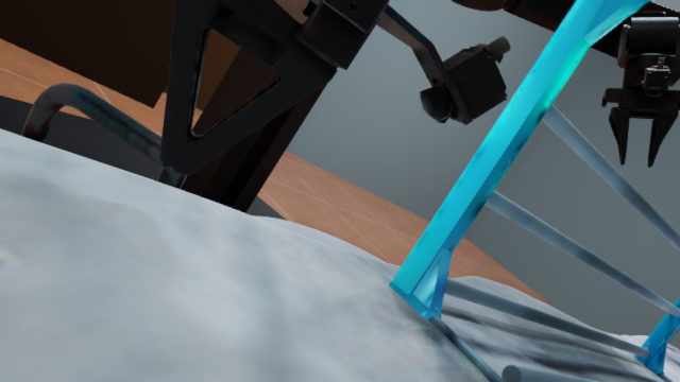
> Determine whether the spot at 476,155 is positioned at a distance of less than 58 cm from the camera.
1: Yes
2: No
1
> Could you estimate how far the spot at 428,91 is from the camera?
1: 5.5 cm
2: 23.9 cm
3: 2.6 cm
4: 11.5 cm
2
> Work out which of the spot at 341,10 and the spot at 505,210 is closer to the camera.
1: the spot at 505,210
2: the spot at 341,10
2
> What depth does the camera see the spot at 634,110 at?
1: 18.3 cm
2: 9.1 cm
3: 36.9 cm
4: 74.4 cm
4
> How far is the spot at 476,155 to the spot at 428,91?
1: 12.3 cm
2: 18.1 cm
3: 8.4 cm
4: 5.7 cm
1
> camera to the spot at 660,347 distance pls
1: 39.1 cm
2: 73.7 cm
2
